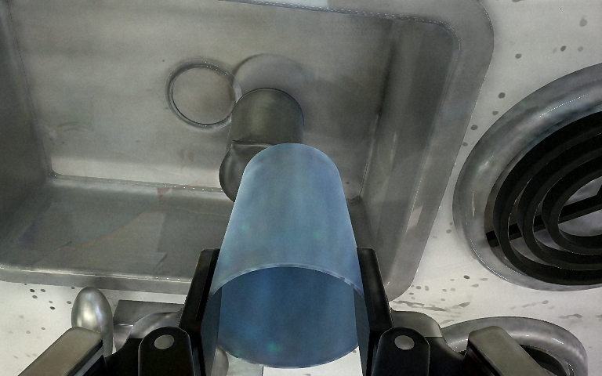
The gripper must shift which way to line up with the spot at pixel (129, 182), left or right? left
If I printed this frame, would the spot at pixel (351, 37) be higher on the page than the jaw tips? yes
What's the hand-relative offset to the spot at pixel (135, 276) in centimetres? 9.0 centimeters to the left, 7.5 centimeters down and 9.3 centimeters forward
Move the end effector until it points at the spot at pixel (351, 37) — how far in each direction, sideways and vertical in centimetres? 3.1 centimeters to the right and 4.7 centimeters up
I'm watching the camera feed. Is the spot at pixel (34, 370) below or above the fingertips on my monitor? below
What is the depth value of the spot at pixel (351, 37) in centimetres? 26.8 centimeters
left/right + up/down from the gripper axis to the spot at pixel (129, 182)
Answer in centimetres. 10.9 centimeters to the left and 4.8 centimeters down
